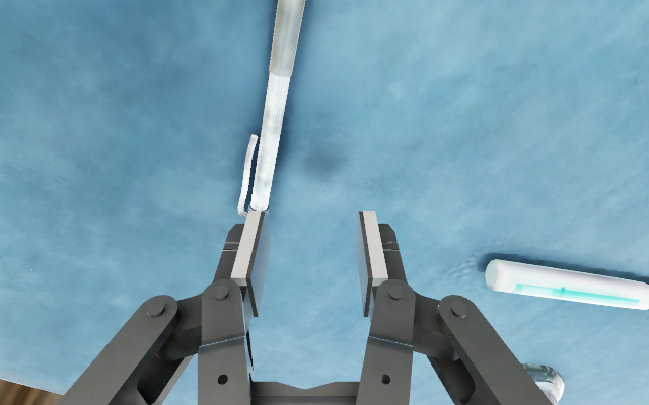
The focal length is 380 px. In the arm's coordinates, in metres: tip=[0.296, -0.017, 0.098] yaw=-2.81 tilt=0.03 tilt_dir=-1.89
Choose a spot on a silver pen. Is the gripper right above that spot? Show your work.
Silver pen: at (275, 104)
Spot straight below the gripper: (313, 177)
Gap right in the picture ≈ -0.015 m
Gap up in the picture ≈ 0.042 m
Picture right, in the arm's axes = (cos(yaw), sin(yaw)) = (cos(-2.81), sin(-2.81)) = (-0.946, -0.326)
Picture up, in the arm's axes = (-sin(yaw), cos(yaw)) = (0.326, -0.946)
Move = gap right × picture right + gap up × picture up = -0.015 × (-0.946, -0.326) + 0.042 × (0.326, -0.946) = (0.028, -0.035) m
Goal = tip + move = (0.296, -0.017) + (0.028, -0.035) = (0.324, -0.052) m
Length of the move = √(0.028² + (-0.035)²) = 0.045 m
Lined up (within 0.02 m)? 0.045 ≥ 0.02, so no
